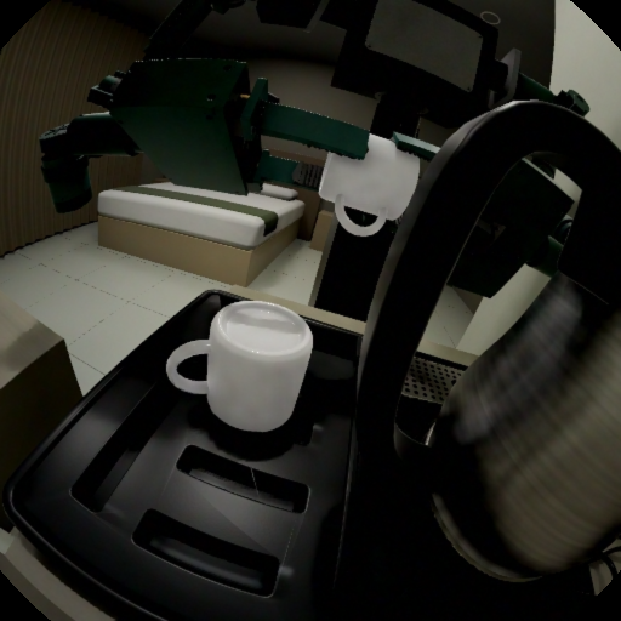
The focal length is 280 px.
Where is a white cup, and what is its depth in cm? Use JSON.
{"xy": [255, 363], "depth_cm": 14.1}
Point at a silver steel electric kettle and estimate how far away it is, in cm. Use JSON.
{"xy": [518, 411], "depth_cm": 8.5}
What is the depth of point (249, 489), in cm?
14.6
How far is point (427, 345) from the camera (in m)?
0.390
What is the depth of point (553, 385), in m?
0.075
